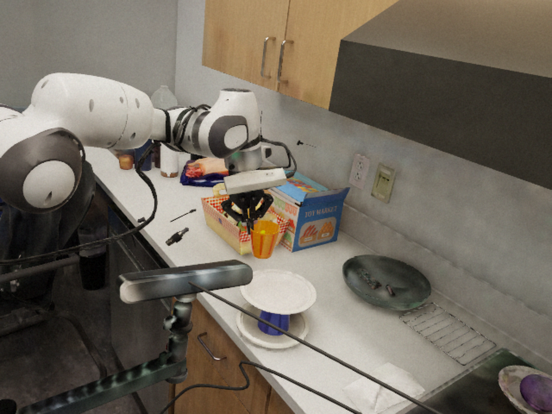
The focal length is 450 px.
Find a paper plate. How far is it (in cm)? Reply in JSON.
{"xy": [268, 287], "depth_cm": 106.9}
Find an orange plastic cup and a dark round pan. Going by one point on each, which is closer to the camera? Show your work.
Orange plastic cup: at (267, 243), depth ≈ 110.7 cm
Dark round pan: at (403, 273), depth ≈ 137.8 cm
Depths: 110.7 < 137.8
Closer: orange plastic cup
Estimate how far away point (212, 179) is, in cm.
186.9
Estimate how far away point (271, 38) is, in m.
1.19
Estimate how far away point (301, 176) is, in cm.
162.8
